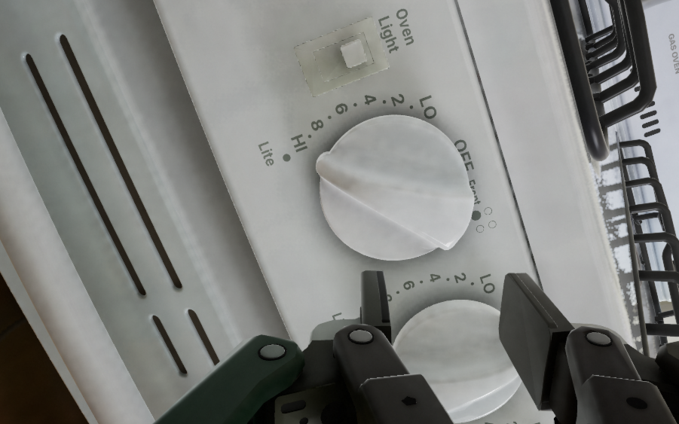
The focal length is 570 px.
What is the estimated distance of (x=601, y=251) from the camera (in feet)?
0.685

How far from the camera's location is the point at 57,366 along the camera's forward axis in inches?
11.98

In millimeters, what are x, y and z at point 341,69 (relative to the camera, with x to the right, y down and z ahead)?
(1, -48, 192)

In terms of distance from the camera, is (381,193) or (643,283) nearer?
(381,193)

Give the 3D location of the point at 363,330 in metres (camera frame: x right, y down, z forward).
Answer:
(0.005, 0.026, 0.122)

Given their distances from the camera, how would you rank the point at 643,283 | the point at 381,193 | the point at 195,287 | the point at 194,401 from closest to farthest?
the point at 194,401 → the point at 381,193 → the point at 195,287 → the point at 643,283

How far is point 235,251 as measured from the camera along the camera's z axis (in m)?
0.254

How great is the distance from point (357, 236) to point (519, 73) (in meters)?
0.078

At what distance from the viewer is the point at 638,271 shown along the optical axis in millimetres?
350

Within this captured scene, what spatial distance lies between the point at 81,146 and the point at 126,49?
45 millimetres

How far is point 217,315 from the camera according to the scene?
0.242m

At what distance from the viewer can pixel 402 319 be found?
0.716 ft

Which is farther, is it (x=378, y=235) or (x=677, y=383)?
(x=378, y=235)

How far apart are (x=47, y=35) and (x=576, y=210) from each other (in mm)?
212

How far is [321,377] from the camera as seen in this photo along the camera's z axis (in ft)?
0.378

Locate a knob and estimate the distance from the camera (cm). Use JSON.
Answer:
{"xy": [391, 208], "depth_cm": 17.7}

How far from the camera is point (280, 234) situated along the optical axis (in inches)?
8.23

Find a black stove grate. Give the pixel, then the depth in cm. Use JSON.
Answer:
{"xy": [628, 13], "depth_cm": 25.1}

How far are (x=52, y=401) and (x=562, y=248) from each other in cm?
30.3
